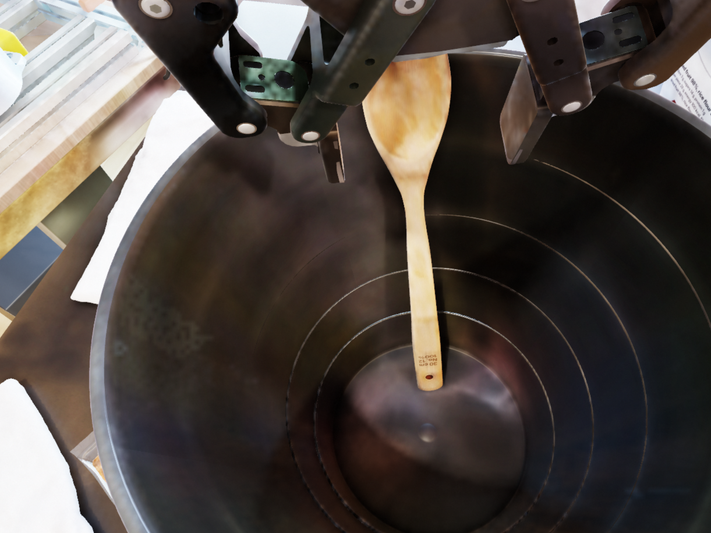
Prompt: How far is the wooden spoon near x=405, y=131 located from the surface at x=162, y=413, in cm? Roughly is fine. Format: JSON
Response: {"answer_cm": 19}

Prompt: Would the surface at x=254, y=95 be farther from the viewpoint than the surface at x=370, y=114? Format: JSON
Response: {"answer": false}

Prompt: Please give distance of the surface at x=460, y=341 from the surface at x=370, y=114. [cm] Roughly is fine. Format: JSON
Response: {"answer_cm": 25}

